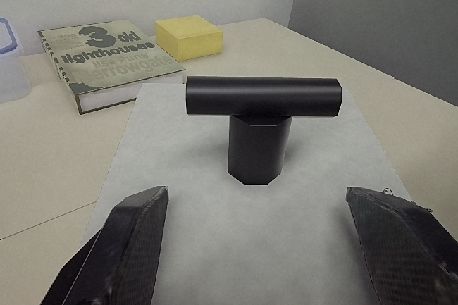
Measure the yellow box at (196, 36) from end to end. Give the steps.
True size ≈ 13.7 cm
Opposite edges: (156, 42), (222, 33)
Apparent size = √((222 - 156)² + (42 - 33)²) = 67 px
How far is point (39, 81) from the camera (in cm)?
48.3
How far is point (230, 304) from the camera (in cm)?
8.8
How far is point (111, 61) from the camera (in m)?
0.481
